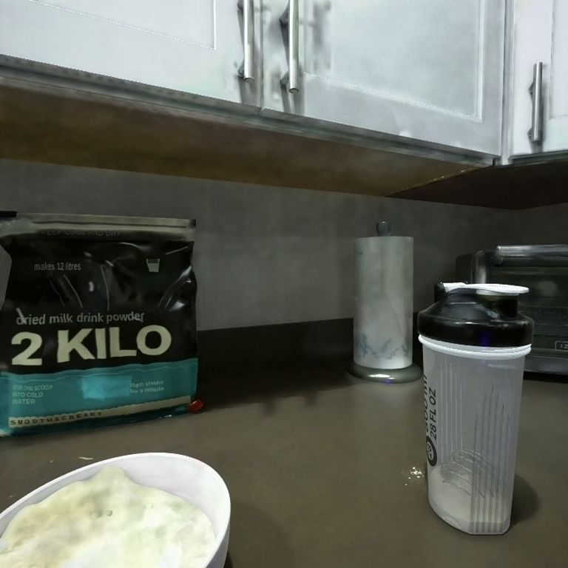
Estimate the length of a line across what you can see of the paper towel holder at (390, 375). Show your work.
True span ≈ 16.2 cm
Edge pixels: (345, 369), (422, 374)
Span in the image = √((422 - 345)² + (374 - 369)²) = 77 px
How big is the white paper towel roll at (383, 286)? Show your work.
True span ≈ 27.9 cm
Edge pixels: (383, 236), (383, 369)
Span in the image = 369 - 236 = 133 px
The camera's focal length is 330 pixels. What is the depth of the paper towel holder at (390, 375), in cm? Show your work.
Distance from the camera = focal length × true span / span in the image = 330 × 16.2 / 77 = 69.4 cm
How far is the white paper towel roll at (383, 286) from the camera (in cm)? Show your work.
Distance from the camera = focal length × true span / span in the image = 330 × 27.9 / 133 = 69.2 cm
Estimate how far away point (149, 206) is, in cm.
66.6
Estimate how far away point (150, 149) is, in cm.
52.7
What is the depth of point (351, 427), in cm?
49.4
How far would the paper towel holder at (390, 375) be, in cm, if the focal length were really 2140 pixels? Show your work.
Distance from the camera = focal length × true span / span in the image = 2140 × 16.2 / 77 = 450.2 cm
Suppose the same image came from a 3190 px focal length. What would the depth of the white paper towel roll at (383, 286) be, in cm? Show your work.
Distance from the camera = focal length × true span / span in the image = 3190 × 27.9 / 133 = 669.2 cm
